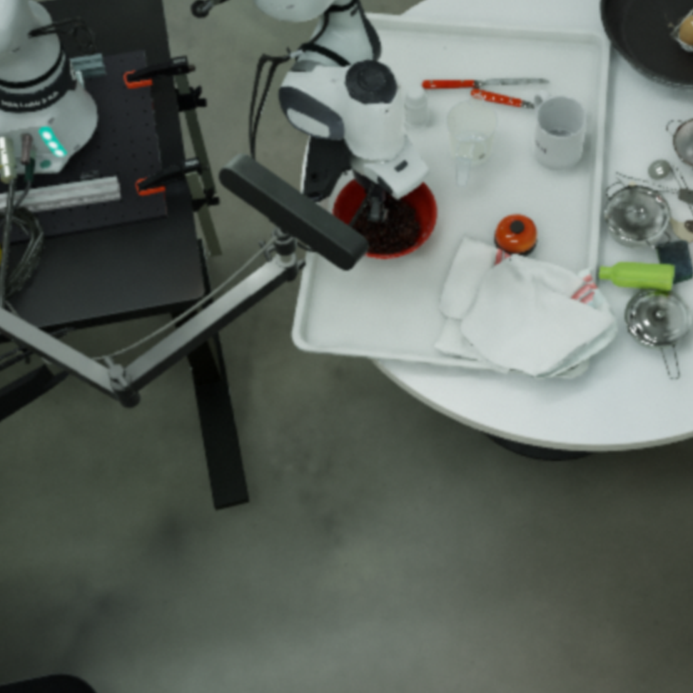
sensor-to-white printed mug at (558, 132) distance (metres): 2.27
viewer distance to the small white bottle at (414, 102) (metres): 2.25
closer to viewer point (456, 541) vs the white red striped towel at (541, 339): white red striped towel at (541, 339)
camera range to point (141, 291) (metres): 2.00
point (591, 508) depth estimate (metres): 2.76
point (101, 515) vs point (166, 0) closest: point (101, 515)
